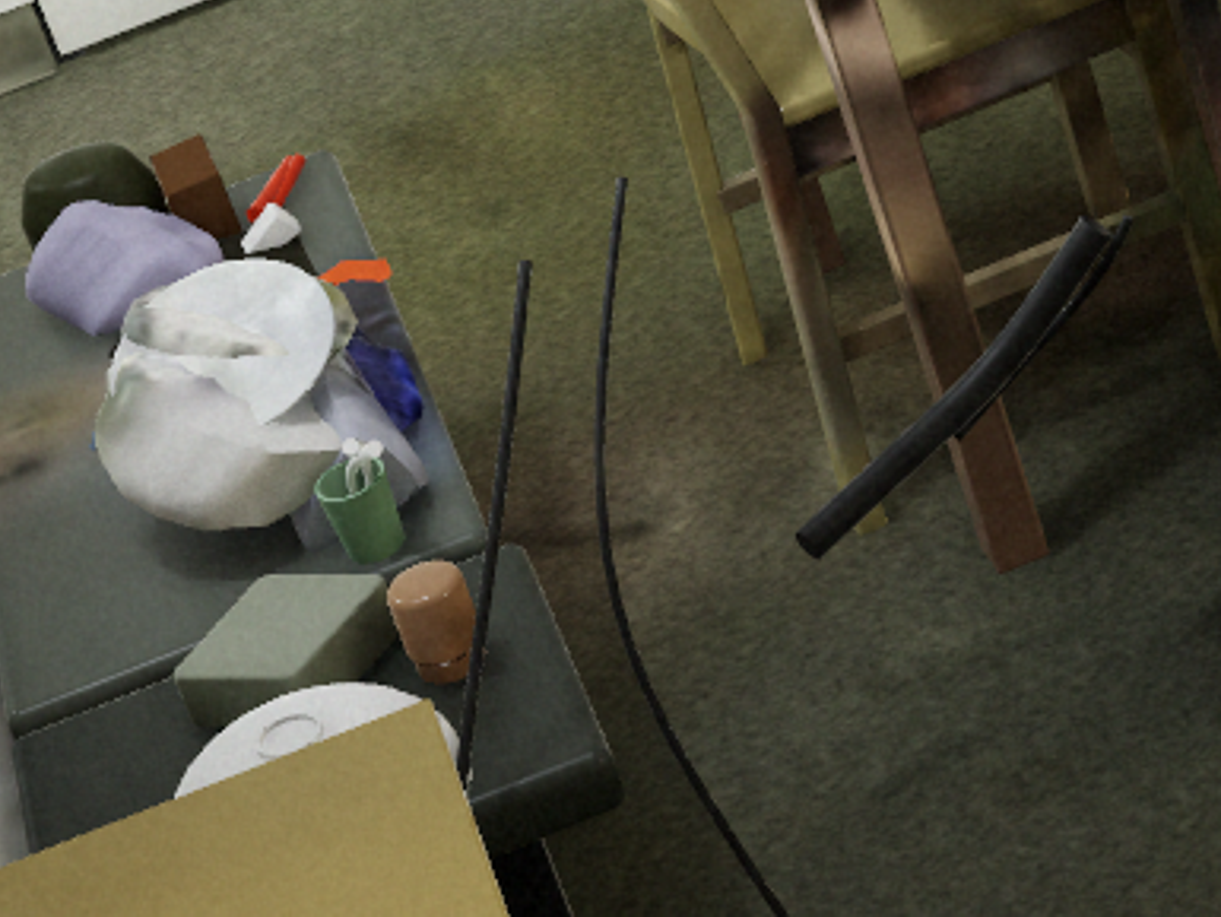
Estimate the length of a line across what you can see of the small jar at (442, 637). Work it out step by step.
True span ≈ 9.1 cm
Opposite edges: (416, 565), (458, 678)
Apparent span = √((458 - 416)² + (678 - 565)²) = 121 px
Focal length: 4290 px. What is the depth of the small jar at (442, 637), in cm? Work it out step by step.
Depth = focal length · true span / apparent span = 4290 · 9.1 / 121 = 322.6 cm
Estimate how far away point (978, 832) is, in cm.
362.2
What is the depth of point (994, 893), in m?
3.546
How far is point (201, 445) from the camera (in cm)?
343.0
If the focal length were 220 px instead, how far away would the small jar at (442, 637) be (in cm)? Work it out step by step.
Depth = focal length · true span / apparent span = 220 · 9.1 / 121 = 16.5 cm
